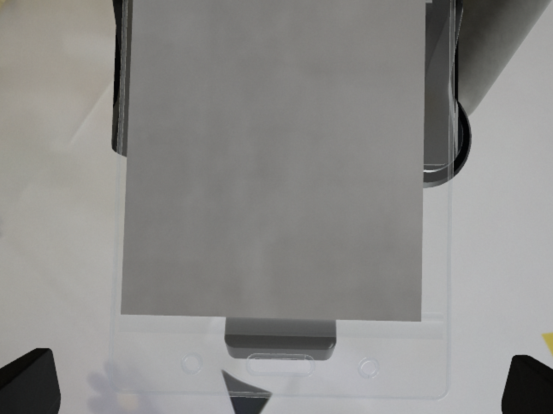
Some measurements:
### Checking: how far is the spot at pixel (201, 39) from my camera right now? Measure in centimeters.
12.6

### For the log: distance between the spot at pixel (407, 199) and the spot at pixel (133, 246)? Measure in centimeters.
6.2

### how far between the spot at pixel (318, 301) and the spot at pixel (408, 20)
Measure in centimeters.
6.6

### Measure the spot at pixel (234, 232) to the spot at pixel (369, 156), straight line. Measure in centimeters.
3.5

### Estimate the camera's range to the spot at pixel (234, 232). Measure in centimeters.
12.5

